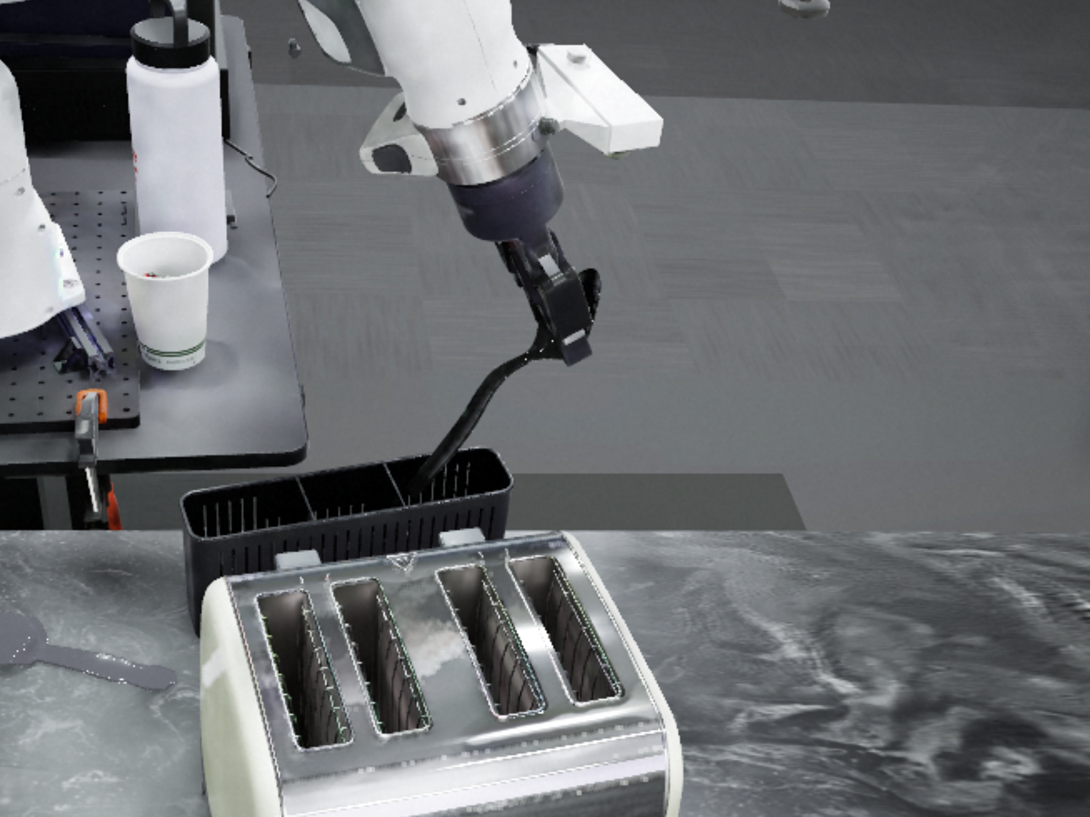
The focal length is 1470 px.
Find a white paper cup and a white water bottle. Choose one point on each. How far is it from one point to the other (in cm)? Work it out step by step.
White paper cup: at (172, 320), depth ≈ 137.8 cm
White water bottle: at (165, 112), depth ≈ 144.6 cm
Offset in the image plane ≈ 21.9 cm
Depth offset = 144.6 − 137.8 = 6.8 cm
Straight-line distance = √(offset in the image plane² + depth offset²) = √(21.9² + 6.8²) = 22.9 cm
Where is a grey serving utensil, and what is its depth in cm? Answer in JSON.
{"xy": [5, 646], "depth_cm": 113.0}
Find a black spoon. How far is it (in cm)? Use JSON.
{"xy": [459, 431], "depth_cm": 115.0}
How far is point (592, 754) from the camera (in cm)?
88.5
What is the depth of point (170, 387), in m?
1.403
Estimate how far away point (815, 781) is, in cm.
109.8
